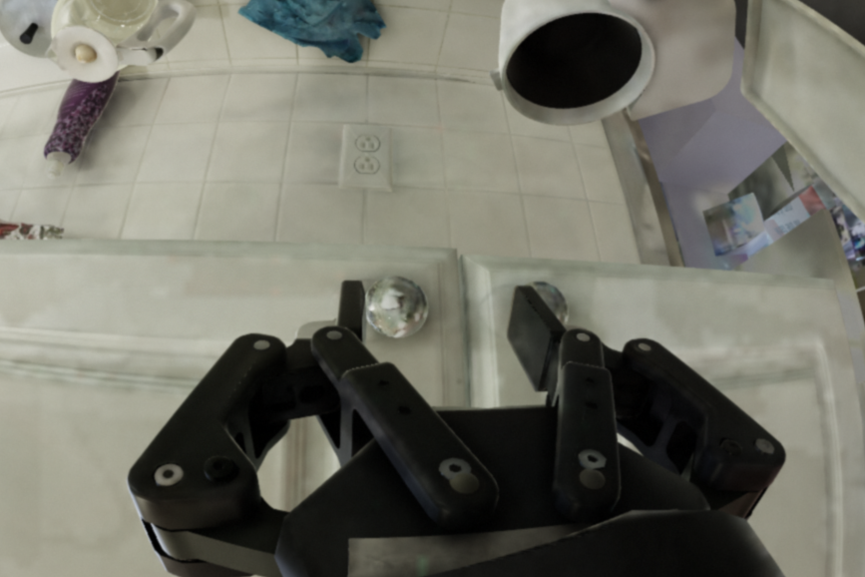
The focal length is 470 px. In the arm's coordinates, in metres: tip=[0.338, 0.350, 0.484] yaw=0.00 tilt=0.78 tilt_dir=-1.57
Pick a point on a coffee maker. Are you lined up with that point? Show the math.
Coffee maker: pixel (613, 35)
Going straight down, the gripper lands: above the picture
Gap right in the picture ≈ 0.197 m
Gap up in the picture ≈ -0.070 m
Picture right, in the arm's axes = (cos(yaw), sin(yaw)) = (cos(0.00), sin(0.00)) = (1.000, 0.000)
Picture up, in the arm's axes = (-sin(yaw), cos(yaw)) = (0.000, 1.000)
Move = gap right * picture right + gap up * picture up = 0.197 * (1.000, 0.000) + (-0.070) * (0.000, 1.000) = (0.197, -0.070) m
Goal = tip + move = (0.338, 0.350) + (0.197, -0.070) = (0.535, 0.280) m
Length of the move = sqrt(0.197^2 + (-0.070)^2) = 0.209 m
Lined up (within 0.02 m)? 0.209 >= 0.02, so no
